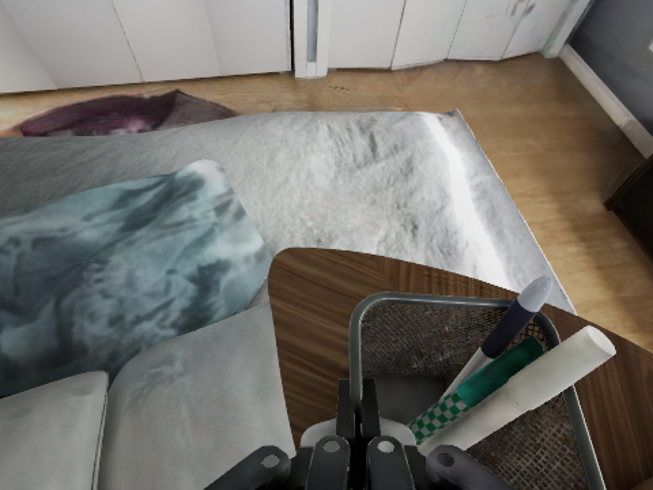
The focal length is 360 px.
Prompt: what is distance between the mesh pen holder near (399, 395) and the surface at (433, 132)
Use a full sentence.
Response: As the crow flies, the mesh pen holder near (399, 395) to the surface at (433, 132) is 1064 millimetres.

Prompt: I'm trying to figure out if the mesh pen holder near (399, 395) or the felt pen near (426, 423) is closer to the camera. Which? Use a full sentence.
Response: Looking at the mesh pen holder near (399, 395) and the felt pen near (426, 423), the camera sits closer to the felt pen.

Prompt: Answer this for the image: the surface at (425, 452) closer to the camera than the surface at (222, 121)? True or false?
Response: True

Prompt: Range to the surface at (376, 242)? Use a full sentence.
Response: In camera coordinates, the surface at (376, 242) has a depth of 863 millimetres.

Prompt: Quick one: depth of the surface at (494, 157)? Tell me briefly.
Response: The scene depth at the surface at (494, 157) is 1768 millimetres.

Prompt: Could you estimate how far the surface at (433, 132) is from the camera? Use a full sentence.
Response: The surface at (433, 132) lies at roughly 1153 millimetres from the camera.

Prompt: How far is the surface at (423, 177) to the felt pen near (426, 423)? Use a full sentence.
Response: In the real scene, the surface at (423, 177) and the felt pen near (426, 423) are separated by 875 millimetres, point to point.

